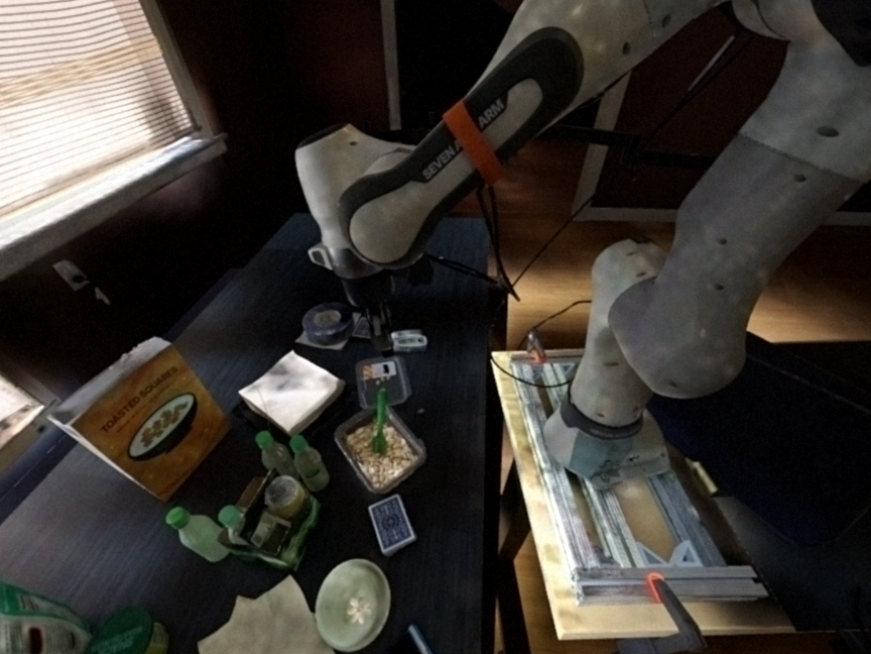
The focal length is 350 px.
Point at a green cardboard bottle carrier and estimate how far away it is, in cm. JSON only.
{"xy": [286, 557], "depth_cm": 58.1}
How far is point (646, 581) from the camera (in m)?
0.53
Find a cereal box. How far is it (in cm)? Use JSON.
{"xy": [119, 406], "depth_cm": 60.0}
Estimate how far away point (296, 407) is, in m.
0.79
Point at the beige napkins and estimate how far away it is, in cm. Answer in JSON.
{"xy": [267, 640], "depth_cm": 55.4}
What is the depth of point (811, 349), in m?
0.91
